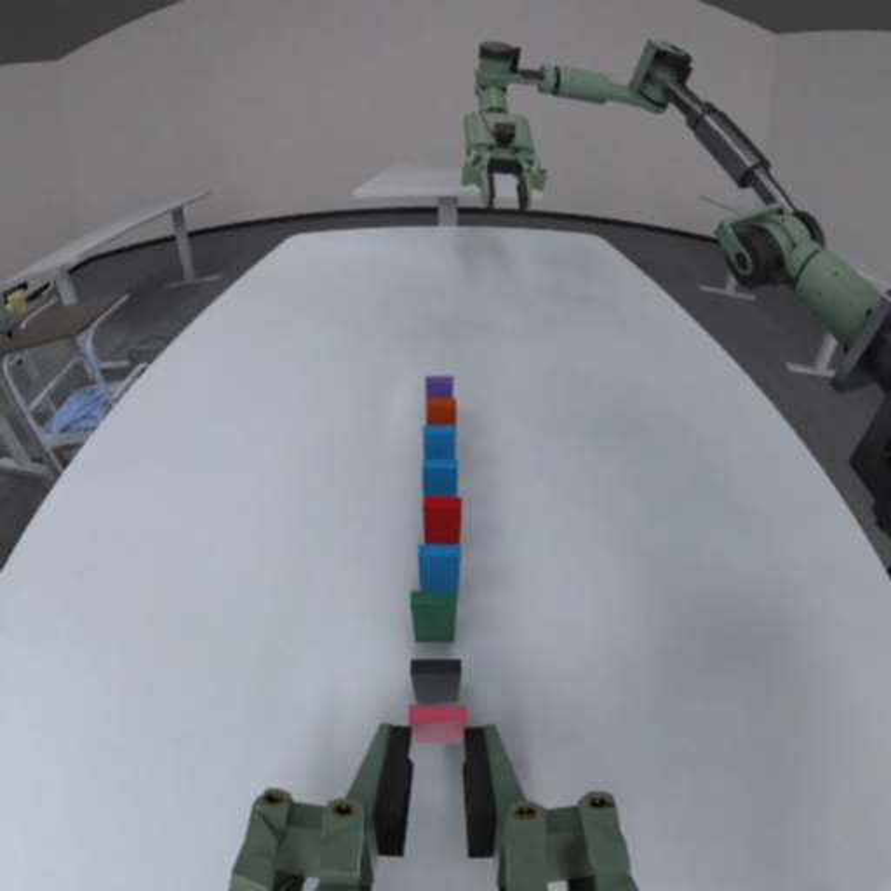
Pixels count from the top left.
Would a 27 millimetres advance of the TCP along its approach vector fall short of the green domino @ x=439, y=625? yes
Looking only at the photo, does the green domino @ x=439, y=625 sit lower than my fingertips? no
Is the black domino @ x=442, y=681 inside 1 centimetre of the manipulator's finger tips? no
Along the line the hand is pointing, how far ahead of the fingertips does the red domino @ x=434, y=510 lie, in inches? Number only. 3
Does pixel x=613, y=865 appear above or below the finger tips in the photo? below
